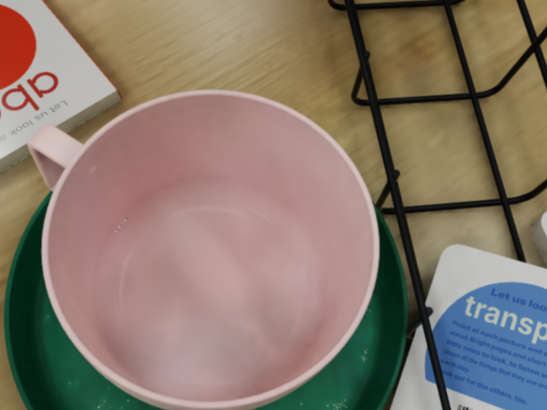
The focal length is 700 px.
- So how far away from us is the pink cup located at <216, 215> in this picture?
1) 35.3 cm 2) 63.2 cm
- 1
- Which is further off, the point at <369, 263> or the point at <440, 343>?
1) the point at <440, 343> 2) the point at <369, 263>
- 1
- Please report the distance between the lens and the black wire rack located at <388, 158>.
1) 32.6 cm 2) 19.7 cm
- 1
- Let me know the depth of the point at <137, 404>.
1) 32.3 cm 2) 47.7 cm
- 1
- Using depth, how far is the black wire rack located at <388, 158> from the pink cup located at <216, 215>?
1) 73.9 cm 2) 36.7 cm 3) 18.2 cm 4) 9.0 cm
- 4
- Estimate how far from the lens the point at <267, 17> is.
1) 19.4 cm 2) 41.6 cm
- 2
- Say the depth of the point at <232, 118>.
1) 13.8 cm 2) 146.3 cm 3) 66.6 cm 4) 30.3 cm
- 4
